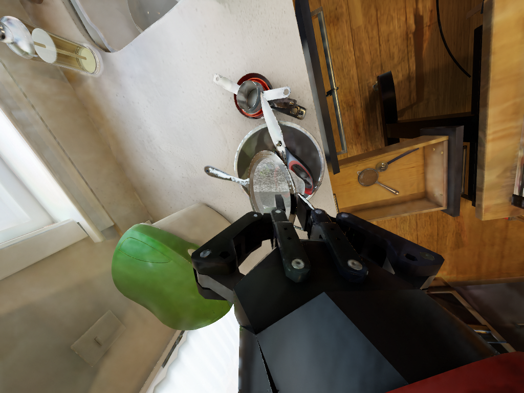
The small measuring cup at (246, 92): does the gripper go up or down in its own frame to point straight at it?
up
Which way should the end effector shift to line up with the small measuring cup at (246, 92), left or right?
left
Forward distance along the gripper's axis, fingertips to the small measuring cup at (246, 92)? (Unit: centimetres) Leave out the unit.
25.3
